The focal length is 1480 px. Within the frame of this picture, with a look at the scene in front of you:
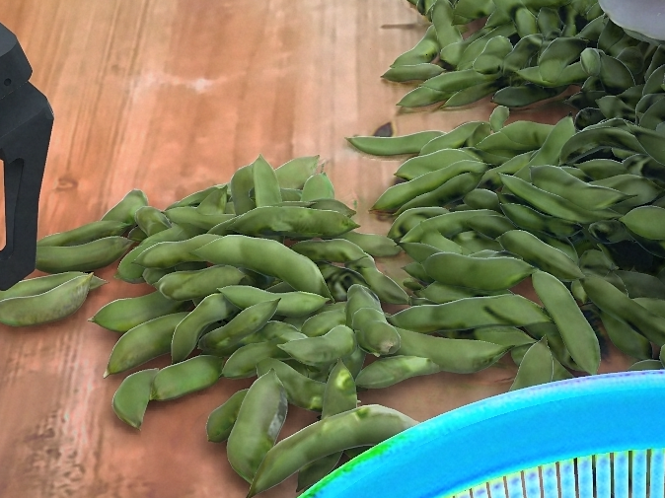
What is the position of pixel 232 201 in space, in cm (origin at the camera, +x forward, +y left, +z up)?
(60.3, 4.1, 1.9)

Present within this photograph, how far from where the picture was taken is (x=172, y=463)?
0.511 metres

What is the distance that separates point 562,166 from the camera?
0.602 metres

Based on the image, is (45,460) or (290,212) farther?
(290,212)

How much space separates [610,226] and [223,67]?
23.5 cm

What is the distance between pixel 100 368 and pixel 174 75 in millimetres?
203

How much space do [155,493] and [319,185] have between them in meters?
0.158

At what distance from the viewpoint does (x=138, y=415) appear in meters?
0.523

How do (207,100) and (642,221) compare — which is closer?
(642,221)

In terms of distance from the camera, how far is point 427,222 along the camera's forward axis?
58.2 centimetres

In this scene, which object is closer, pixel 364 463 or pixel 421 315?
pixel 364 463

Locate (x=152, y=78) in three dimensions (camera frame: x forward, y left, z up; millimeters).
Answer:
(707, 86, 82)

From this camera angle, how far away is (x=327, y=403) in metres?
0.509

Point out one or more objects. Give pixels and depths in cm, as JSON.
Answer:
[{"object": "green pod", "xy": [342, 223], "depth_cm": 57.3}, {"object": "long pod", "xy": [296, 457], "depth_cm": 48.7}]

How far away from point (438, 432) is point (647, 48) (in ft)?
1.007

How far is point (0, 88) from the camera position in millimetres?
447

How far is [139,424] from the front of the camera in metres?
0.521

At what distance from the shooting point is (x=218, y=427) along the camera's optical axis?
51.0 centimetres
